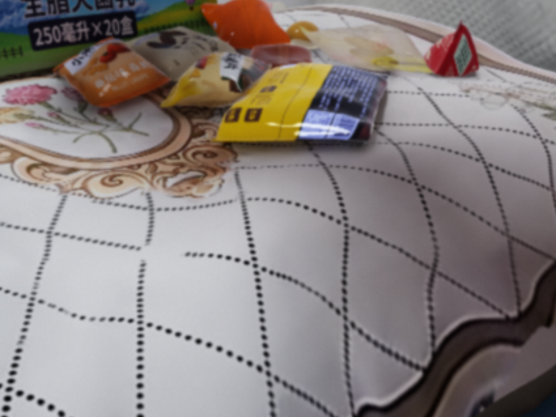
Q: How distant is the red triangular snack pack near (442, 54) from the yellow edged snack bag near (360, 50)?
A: 8.6 centimetres
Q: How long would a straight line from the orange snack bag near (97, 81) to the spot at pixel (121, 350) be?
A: 35.5 centimetres
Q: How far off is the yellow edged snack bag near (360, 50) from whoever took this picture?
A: 61.5 centimetres
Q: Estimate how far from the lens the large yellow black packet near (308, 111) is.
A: 48.4 centimetres
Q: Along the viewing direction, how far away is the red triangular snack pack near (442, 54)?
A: 63.9 centimetres
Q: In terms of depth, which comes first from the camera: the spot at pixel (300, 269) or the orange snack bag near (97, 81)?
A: the spot at pixel (300, 269)
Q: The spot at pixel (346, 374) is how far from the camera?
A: 32.9 centimetres
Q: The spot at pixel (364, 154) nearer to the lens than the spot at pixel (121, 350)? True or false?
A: false
